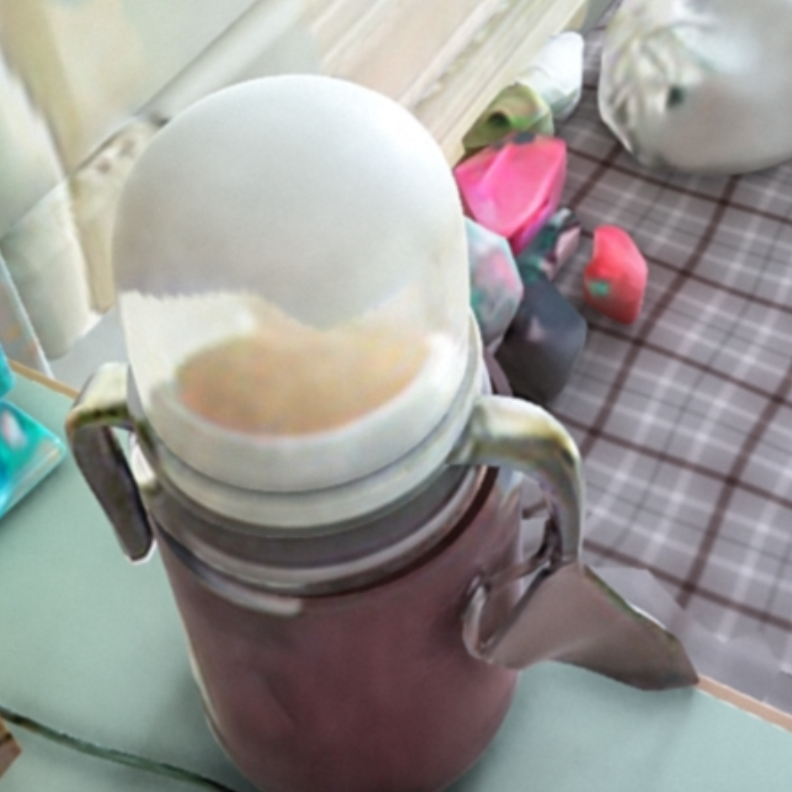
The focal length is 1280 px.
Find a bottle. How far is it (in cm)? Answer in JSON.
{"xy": [415, 609], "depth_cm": 25.6}
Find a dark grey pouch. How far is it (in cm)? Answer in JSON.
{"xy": [540, 358], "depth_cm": 65.3}
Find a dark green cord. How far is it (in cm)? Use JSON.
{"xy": [132, 759], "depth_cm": 33.3}
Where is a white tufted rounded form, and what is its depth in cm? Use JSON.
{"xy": [737, 64], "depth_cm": 72.7}
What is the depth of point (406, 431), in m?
0.24
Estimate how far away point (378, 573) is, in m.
0.26
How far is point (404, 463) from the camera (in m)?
0.24
